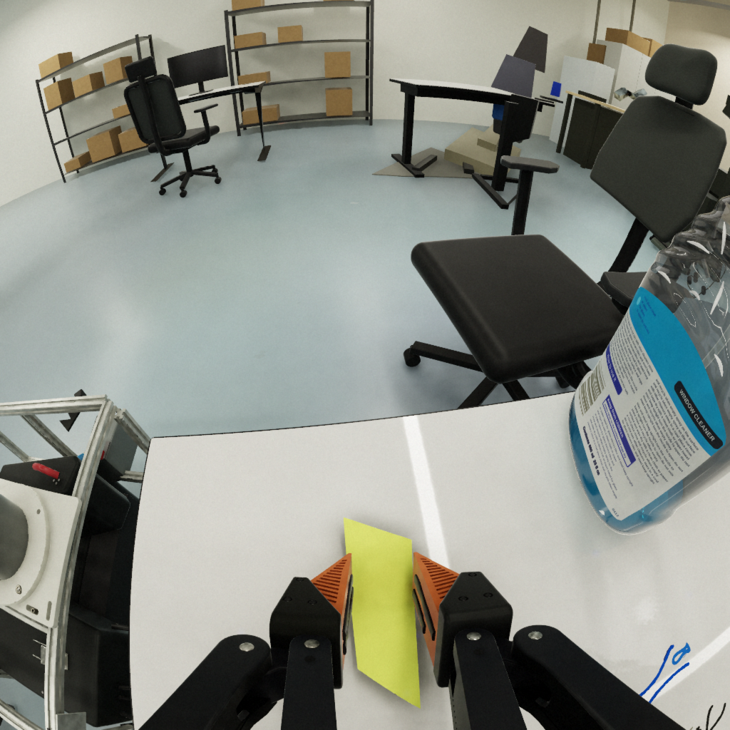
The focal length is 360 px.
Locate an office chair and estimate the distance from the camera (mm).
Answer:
[664,148], 576 mm

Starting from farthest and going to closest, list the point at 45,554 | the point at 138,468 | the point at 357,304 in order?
the point at 357,304 > the point at 138,468 > the point at 45,554

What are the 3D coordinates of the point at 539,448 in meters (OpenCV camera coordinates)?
(0.115, 0.055, 0.216)

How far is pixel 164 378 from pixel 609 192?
164.0cm

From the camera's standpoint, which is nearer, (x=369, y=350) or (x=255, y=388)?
(x=255, y=388)

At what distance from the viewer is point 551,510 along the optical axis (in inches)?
7.37

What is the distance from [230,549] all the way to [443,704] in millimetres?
139

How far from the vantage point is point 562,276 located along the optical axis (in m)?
0.859

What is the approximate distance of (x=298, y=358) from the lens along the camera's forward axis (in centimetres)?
132.5

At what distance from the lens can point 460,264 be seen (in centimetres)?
86.8

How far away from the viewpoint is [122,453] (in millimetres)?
675

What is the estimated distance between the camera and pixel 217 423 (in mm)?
1129

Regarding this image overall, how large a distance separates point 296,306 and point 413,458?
1.385 metres

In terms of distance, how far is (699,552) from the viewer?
0.494 feet

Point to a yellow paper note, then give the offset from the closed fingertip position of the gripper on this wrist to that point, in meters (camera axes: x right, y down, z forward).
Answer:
[388,621], offset (0.003, 0.019, -0.009)

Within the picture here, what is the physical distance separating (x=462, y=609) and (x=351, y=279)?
163.3 centimetres

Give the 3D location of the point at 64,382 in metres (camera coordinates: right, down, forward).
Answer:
(-1.335, 0.078, 1.226)

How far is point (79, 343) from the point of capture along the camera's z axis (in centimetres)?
138.8

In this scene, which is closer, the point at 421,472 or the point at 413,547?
the point at 413,547
